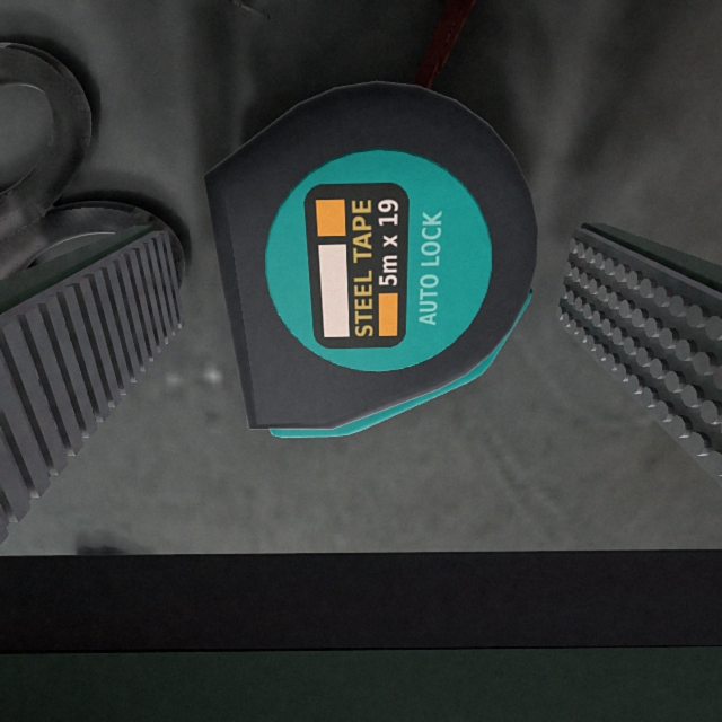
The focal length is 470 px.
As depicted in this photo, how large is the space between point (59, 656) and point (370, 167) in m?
0.089

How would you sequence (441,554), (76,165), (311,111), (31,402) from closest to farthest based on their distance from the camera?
(441,554) → (31,402) → (311,111) → (76,165)

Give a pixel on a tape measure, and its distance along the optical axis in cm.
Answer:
[355,214], 9.6 cm

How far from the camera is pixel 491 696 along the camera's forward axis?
0.018 metres

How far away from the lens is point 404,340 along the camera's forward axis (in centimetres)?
10.9

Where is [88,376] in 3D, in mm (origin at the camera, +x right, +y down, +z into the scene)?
(-41, 2, 71)

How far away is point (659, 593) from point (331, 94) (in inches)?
3.65

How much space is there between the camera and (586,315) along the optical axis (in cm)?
9.5

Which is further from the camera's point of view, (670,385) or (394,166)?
(394,166)

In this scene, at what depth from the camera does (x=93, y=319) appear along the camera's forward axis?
72 mm

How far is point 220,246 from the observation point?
3.95 inches

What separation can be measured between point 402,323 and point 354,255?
0.062ft

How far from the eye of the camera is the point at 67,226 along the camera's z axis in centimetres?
12.1

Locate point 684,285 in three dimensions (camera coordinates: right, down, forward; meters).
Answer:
(0.047, -0.011, 0.068)

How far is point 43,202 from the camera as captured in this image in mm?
120

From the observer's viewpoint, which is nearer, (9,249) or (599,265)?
(599,265)

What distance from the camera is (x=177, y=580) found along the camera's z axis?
2.3cm
